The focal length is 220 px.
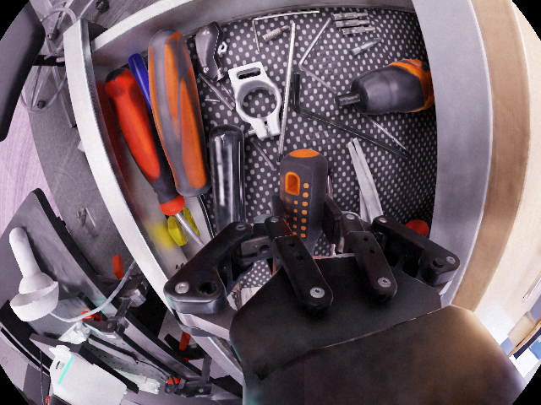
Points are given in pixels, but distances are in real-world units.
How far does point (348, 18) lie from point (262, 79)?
8.6cm

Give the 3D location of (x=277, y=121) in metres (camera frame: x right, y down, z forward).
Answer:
(0.005, -0.053, 0.137)

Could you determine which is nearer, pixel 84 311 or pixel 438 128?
pixel 438 128

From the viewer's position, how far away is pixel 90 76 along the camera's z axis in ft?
0.26

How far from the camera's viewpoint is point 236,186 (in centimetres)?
14.4

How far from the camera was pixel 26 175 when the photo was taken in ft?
2.73

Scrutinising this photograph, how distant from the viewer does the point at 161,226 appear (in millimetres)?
163

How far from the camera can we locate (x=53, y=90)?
650mm

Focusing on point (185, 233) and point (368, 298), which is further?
point (185, 233)

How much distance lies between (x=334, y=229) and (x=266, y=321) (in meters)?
0.08

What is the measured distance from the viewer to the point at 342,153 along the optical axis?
0.16 metres

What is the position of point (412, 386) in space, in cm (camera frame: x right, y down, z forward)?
(2.2, 2.8, 2.0)

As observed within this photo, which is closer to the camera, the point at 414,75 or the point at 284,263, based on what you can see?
the point at 284,263

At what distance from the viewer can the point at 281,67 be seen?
0.13 metres

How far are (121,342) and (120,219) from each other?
0.982 feet

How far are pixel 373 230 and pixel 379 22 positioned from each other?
163mm

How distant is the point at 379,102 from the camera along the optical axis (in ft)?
0.37
